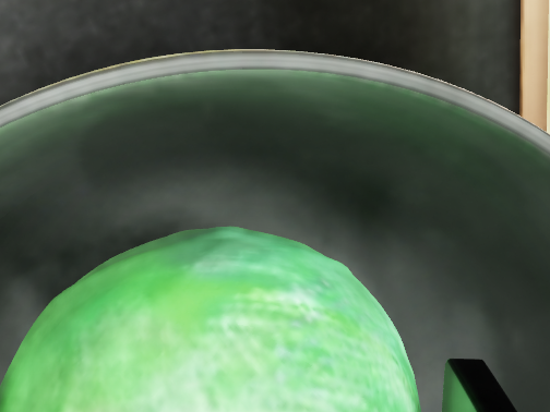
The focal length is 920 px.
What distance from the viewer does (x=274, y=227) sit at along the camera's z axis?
196mm

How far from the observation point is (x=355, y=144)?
0.176m

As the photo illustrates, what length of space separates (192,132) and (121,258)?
30 mm

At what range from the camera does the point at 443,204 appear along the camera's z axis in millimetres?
183

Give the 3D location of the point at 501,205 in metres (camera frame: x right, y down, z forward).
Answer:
(0.042, 0.000, 0.173)

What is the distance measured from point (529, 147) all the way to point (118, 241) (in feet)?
0.293

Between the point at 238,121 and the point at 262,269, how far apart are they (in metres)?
0.036

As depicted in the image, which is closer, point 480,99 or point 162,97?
point 480,99

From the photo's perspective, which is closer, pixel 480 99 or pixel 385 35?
pixel 480 99

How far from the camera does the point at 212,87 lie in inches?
6.01

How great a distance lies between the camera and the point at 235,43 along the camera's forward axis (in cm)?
18.9

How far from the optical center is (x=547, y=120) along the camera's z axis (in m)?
0.202

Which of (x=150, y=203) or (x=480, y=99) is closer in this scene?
(x=480, y=99)

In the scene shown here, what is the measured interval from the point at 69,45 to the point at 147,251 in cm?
5.4

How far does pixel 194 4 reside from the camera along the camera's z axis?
0.609 feet

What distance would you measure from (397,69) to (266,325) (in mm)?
43

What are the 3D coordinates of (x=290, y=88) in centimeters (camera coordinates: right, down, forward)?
(0.3, -2.0, 15.4)

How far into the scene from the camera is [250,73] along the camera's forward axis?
0.141 m

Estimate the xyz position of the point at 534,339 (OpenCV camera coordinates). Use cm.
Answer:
(5.4, 2.8, 19.2)

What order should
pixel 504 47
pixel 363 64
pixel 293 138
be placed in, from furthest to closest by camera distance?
1. pixel 504 47
2. pixel 293 138
3. pixel 363 64

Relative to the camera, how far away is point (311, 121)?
0.558 feet

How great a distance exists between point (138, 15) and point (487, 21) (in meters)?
0.074

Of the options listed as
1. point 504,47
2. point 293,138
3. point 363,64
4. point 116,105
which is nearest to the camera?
point 363,64
